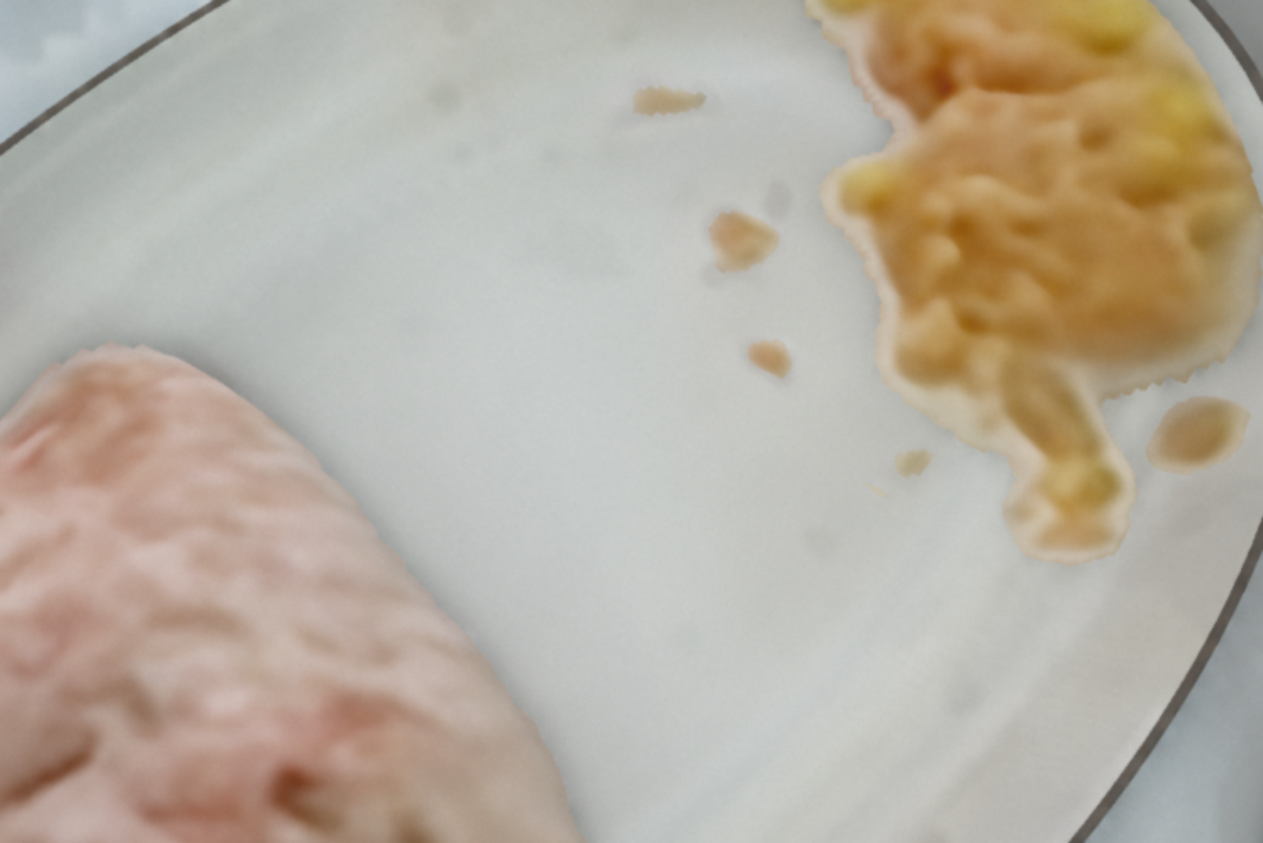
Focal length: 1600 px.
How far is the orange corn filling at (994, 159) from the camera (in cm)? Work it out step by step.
Physical size: about 6.9 cm
Edge pixels: (844, 228), (1201, 65)
Size in pixels = sqrt((1201 - 844)^2 + (228 - 65)^2) = 392 px
Distance = focal length * physical size / size in pixels = 1600 * 6.9 / 392 = 28.2 cm
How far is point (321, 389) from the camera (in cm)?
27.5
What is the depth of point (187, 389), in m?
0.259
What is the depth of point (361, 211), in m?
0.287
